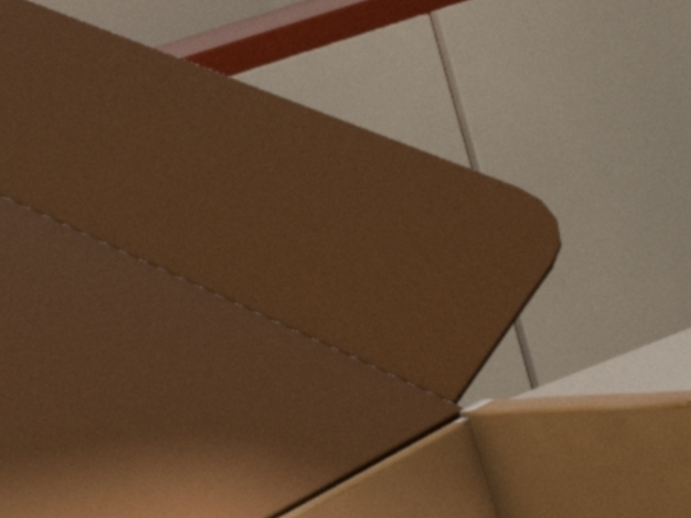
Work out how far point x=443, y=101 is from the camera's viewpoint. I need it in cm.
209.3
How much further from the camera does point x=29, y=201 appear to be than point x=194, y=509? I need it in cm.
10.9
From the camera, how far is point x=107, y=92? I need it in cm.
50.7
